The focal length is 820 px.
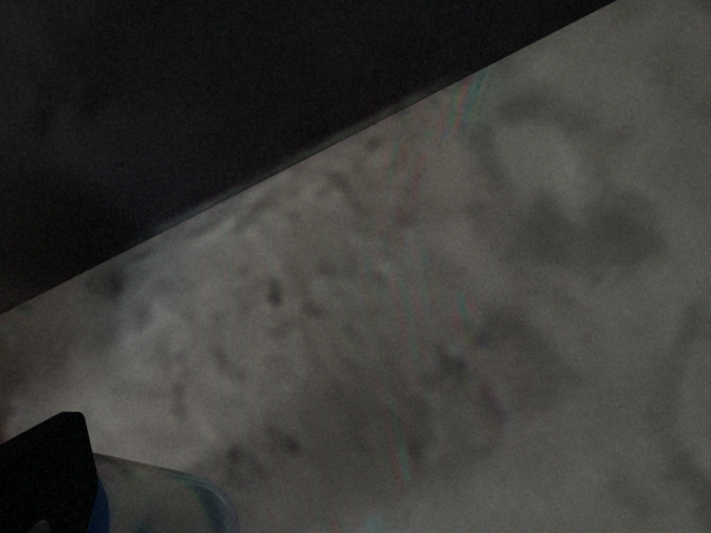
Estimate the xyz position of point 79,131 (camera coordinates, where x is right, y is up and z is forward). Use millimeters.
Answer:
(-128, 63, 388)

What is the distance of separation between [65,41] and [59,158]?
0.066 meters

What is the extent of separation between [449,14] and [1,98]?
21.0 centimetres

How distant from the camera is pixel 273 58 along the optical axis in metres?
0.391

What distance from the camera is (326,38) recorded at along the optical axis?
0.391 meters

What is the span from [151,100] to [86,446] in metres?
0.295

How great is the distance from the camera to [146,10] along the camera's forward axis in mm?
350

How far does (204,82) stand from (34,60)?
0.242 feet

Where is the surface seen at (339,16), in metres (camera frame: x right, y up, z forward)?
(-0.007, 0.117, 0.384)

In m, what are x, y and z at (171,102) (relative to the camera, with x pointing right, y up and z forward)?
(-0.087, 0.078, 0.391)

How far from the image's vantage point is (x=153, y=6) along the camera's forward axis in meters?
0.350

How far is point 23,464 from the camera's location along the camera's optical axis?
0.321 ft

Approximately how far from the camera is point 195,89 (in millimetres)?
390

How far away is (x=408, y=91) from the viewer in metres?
0.435

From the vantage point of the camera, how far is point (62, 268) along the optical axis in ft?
1.490

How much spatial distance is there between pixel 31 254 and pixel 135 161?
0.080m

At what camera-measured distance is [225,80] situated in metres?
0.392
